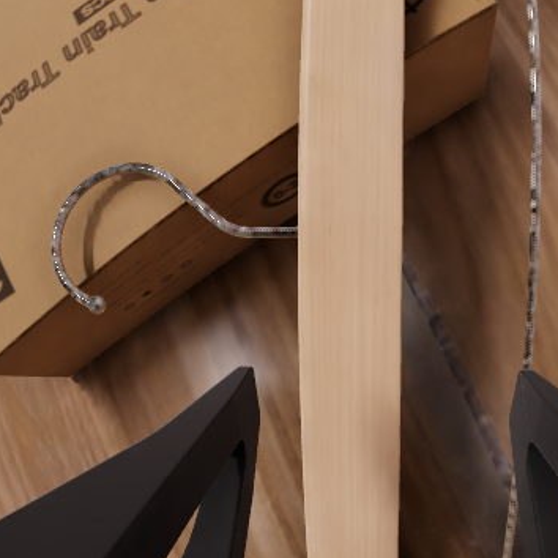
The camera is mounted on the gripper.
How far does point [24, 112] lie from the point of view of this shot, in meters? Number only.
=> 0.19
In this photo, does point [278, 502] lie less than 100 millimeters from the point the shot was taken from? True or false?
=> false
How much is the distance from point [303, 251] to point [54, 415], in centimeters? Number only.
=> 15
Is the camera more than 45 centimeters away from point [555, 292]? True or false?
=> false
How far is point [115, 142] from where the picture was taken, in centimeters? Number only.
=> 17
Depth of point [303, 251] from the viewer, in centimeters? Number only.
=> 15
